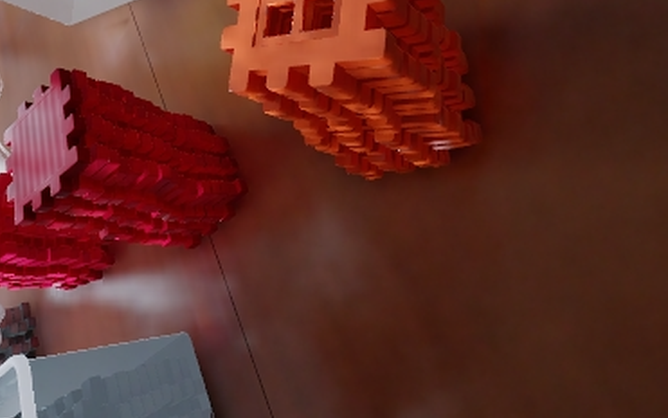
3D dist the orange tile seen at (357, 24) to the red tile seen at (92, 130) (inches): 4.8
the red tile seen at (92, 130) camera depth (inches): 6.9
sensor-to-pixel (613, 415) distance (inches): 6.3
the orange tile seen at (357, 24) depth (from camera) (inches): 4.3
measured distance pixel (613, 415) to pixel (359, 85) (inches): 4.8
